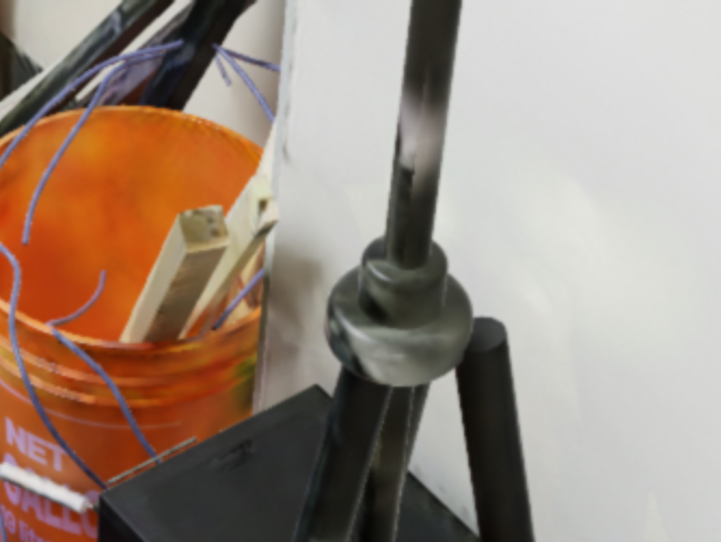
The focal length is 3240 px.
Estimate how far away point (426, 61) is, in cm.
146.0
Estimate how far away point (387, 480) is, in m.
1.640
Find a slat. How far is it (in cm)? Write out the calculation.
Location: (162, 316)
Endpoints: (153, 265), (205, 289)
Span in the image = sqrt((205 - 153)**2 + (289 - 265)**2) = 57 px
Actual span ~ 4.4 cm
Distance = focal length * actual span / span in the image = 3240 * 4.4 / 57 = 250.1 cm
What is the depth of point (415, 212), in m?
1.520
